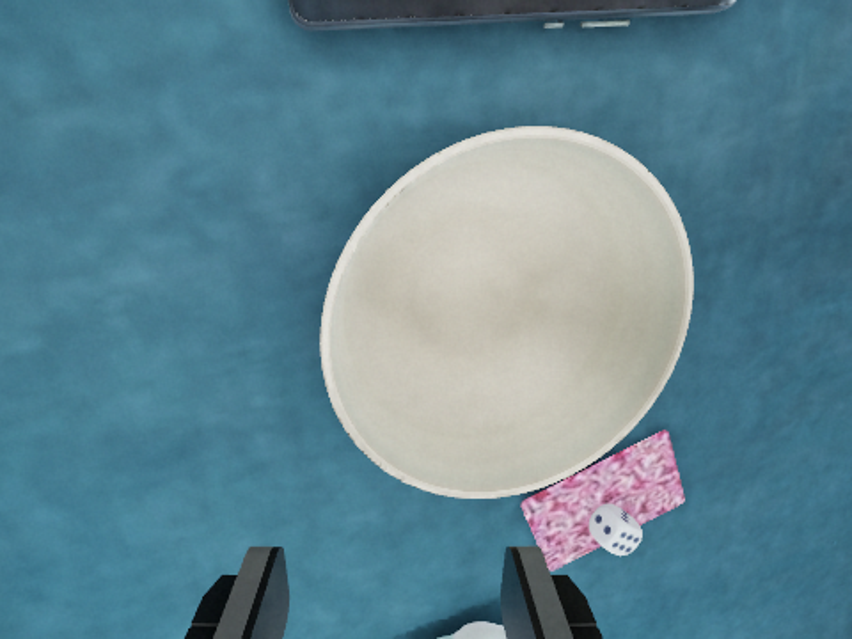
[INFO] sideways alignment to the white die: 107 mm right
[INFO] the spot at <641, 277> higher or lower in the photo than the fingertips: higher
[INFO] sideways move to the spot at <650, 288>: 85 mm right
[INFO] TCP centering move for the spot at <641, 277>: 83 mm right / 48 mm up
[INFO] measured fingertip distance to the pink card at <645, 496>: 198 mm
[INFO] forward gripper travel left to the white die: 97 mm
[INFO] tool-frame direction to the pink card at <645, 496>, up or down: down
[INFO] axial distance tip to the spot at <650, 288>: 74 mm
